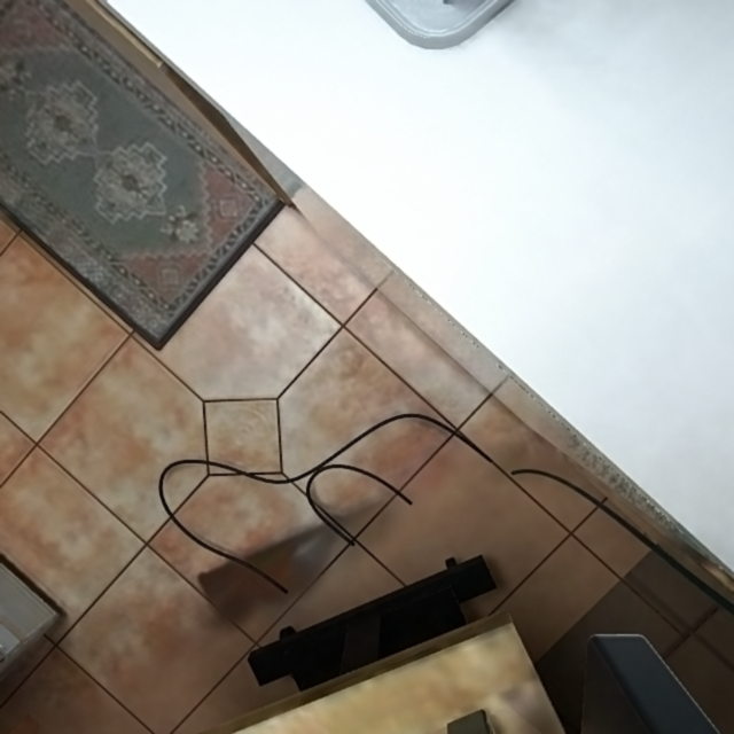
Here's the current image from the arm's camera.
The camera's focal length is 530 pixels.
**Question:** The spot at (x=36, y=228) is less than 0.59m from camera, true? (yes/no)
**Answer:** No.

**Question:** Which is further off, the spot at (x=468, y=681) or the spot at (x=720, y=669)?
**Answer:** spot at (x=720, y=669)

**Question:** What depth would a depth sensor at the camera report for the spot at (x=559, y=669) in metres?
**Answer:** 1.30

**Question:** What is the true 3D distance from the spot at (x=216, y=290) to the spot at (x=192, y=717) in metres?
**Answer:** 1.08

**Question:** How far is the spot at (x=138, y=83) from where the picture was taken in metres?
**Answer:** 1.23

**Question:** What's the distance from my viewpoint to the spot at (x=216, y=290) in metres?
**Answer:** 1.26

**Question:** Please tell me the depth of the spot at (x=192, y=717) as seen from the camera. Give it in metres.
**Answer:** 1.35

